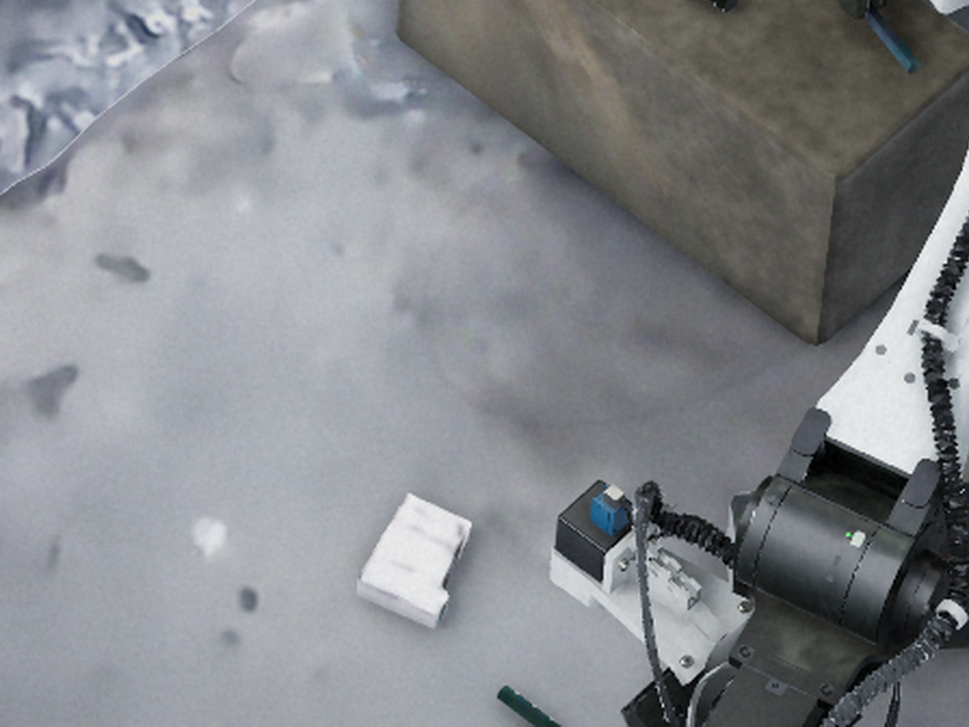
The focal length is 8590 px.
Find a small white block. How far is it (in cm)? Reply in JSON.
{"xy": [396, 576], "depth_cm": 386.5}
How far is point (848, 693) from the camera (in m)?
3.53
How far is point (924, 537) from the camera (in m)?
3.53
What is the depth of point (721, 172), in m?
3.94
